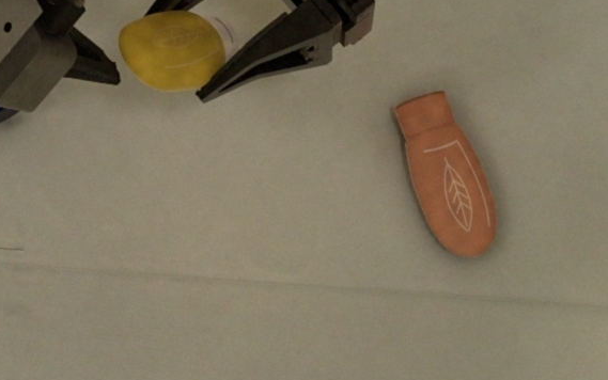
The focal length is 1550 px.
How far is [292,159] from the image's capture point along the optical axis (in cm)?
97.7

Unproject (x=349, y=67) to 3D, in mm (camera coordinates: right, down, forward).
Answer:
(29, -78, 995)

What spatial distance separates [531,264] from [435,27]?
0.165 metres

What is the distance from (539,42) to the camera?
100.8 cm

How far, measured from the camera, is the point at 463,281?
3.165ft

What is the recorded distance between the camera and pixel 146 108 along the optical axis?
978mm

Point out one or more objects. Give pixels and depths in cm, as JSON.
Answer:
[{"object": "yellow bottle", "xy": [183, 44], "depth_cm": 80.1}, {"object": "orange-brown bottle", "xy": [448, 172], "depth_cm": 95.2}]

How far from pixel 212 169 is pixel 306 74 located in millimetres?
87

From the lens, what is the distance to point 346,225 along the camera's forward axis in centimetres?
96.8

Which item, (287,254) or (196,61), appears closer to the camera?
(196,61)

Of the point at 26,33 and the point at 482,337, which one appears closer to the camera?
the point at 26,33

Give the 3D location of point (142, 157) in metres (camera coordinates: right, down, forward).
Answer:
(-0.101, -0.020, 0.970)

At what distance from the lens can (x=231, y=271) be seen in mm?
956

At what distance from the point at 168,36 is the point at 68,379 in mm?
247

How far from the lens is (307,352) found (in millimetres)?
947

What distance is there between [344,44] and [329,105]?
0.144m

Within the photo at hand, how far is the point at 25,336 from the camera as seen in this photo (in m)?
0.937

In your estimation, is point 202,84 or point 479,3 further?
point 479,3
